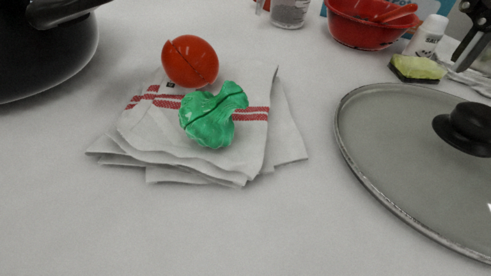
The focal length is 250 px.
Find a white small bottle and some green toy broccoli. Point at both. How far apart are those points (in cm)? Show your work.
White small bottle: at (422, 36), depth ≈ 41.4 cm
Green toy broccoli: at (188, 109), depth ≈ 19.3 cm
Gap in the image plane ≈ 36.5 cm
Depth gap = 41.4 − 19.3 = 22.1 cm
Straight-line distance = √(gap in the image plane² + depth gap²) = √(36.5² + 22.1²) = 42.7 cm
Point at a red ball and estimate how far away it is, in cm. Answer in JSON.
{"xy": [172, 55], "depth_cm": 24.6}
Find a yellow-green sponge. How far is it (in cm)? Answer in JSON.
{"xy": [428, 68], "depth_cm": 37.2}
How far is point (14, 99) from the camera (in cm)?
25.2
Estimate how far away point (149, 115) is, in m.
0.24
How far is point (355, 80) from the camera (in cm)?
37.2
